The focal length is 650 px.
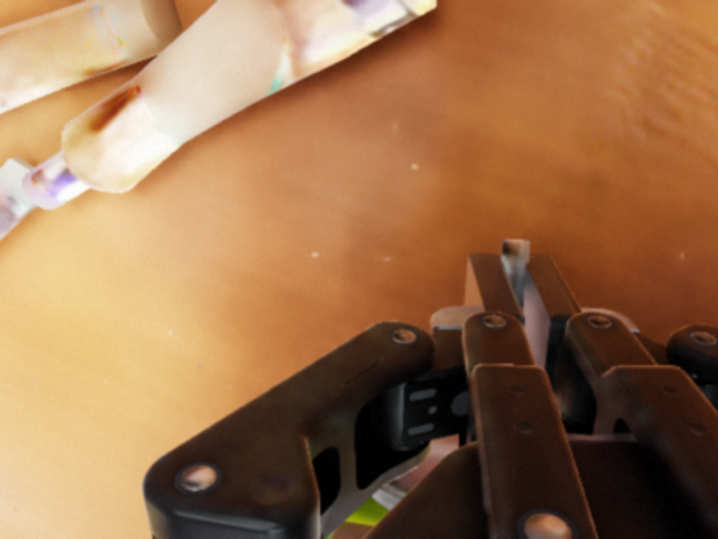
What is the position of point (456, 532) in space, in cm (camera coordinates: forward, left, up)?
(8.1, -1.2, -3.3)

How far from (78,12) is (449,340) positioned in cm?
17.2

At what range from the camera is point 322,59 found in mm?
191

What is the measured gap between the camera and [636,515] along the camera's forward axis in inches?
3.27

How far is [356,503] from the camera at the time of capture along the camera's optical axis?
116 mm

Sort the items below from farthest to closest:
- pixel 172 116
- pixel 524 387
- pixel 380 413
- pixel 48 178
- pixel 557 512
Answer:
pixel 48 178 → pixel 172 116 → pixel 380 413 → pixel 524 387 → pixel 557 512

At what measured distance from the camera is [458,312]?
142mm

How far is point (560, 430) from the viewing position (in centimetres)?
8.9

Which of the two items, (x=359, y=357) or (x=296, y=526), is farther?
(x=359, y=357)

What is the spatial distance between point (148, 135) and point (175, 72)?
2.5cm

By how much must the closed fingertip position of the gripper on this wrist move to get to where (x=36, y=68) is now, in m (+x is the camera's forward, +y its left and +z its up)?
(0.058, 0.151, 0.074)

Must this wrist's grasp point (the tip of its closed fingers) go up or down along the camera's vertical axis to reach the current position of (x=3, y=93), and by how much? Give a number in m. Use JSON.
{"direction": "up", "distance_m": 0.069}

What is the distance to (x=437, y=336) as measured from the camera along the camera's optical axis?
0.436 ft

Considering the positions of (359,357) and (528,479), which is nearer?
(528,479)

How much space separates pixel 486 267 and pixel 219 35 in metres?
0.104

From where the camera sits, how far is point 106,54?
0.220m

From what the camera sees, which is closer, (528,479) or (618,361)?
(528,479)

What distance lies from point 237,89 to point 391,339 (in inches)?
4.44

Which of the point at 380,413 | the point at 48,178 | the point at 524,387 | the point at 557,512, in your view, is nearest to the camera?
the point at 557,512

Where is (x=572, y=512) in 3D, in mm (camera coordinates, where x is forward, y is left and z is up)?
(75, -25, -29)

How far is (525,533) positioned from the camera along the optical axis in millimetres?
72

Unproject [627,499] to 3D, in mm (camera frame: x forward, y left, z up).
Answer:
(86, -36, -31)

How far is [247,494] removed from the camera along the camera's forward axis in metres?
0.085

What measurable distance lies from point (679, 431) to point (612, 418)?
1.6cm

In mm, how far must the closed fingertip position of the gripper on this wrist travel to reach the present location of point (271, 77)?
94

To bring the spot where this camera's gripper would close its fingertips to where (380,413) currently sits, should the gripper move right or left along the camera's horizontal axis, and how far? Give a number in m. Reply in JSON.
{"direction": "left", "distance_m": 0.035}
